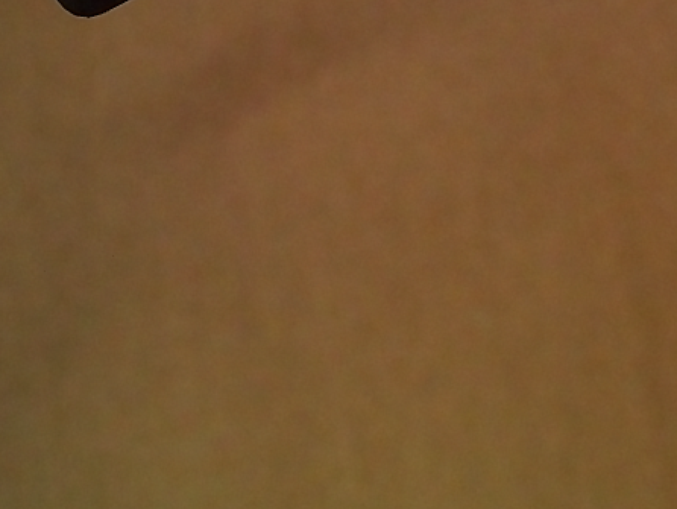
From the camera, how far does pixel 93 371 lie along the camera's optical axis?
3.420 feet

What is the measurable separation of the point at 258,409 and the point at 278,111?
0.147 meters

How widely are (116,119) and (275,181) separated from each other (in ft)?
0.247

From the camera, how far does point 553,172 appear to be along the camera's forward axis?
1119mm

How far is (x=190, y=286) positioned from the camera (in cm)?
106.8

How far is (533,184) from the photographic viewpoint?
111.5cm

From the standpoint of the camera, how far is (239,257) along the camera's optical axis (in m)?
1.078

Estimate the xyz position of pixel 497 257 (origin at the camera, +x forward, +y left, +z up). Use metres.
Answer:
(1.094, -0.068, -0.001)

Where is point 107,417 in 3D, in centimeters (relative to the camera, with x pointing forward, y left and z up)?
(103.3, 9.4, -6.6)

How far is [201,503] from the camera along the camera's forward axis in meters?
1.019

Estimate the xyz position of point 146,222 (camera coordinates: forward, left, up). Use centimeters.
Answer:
(108.1, 8.2, 1.4)

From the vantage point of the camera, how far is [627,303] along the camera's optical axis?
109.1 centimetres

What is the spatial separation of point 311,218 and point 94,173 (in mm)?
95

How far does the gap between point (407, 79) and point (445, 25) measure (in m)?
0.036

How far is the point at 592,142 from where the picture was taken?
113.0 centimetres

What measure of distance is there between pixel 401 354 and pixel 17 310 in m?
0.161

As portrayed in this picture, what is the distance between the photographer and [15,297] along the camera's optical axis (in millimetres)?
1055
